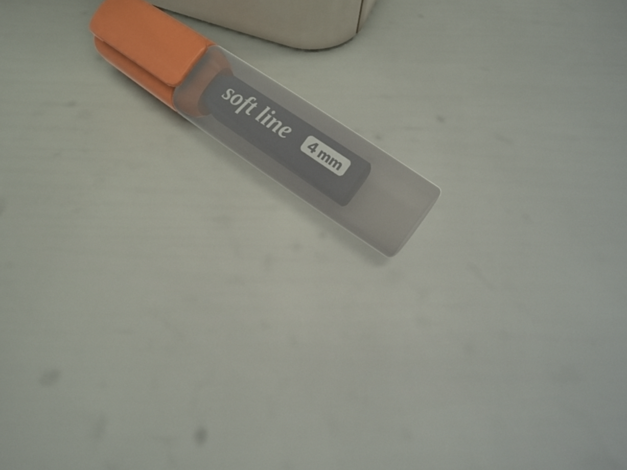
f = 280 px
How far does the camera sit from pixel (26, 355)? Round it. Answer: 7cm.
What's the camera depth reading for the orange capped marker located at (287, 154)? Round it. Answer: 8cm.
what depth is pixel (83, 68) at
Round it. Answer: 10cm.
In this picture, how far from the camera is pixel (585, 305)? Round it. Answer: 8cm.
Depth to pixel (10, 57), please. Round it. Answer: 10cm.
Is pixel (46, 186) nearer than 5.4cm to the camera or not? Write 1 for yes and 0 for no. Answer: 0
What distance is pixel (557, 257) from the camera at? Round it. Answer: 9cm.
